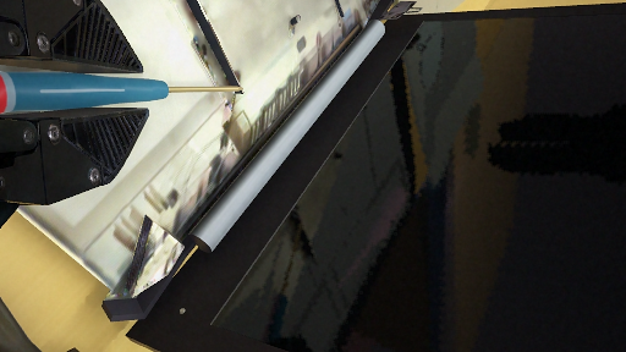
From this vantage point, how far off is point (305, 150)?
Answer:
It's roughly 30.2 cm from the lens.
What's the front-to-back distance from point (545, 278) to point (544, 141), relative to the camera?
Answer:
Depth difference is 5.9 cm.
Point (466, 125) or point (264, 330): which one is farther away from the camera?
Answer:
Point (466, 125) sits farther back.
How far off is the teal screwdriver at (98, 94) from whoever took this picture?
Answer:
I'd estimate 18.4 cm.
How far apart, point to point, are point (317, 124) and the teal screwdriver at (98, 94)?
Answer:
They're about 16.7 cm apart.
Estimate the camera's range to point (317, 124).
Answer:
It's 32.3 cm away.
